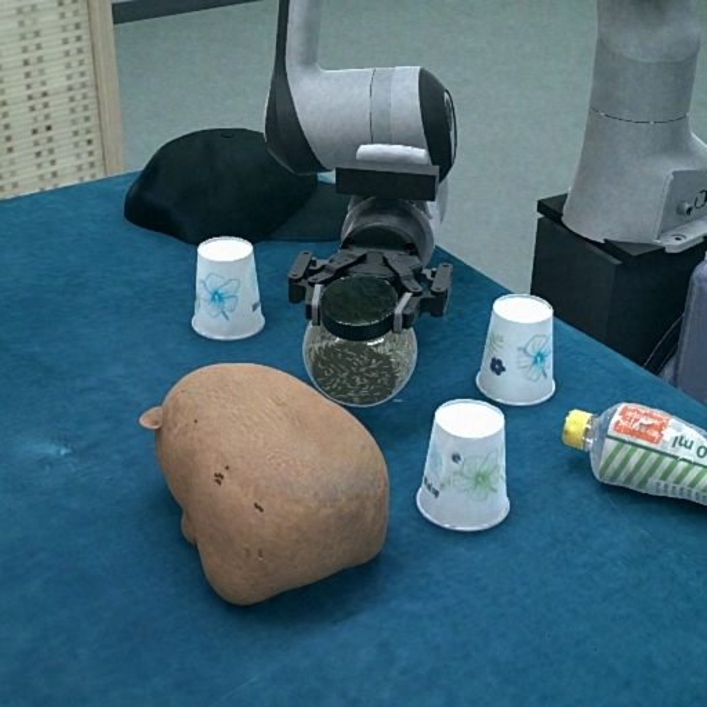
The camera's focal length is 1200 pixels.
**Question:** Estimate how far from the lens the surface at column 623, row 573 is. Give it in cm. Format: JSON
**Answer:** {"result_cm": 89.2}

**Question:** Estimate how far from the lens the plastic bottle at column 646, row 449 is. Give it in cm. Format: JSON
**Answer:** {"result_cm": 93.9}

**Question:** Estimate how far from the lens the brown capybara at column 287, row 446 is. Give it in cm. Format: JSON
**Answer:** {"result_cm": 82.0}

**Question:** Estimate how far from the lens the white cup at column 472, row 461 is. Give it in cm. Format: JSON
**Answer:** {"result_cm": 90.5}

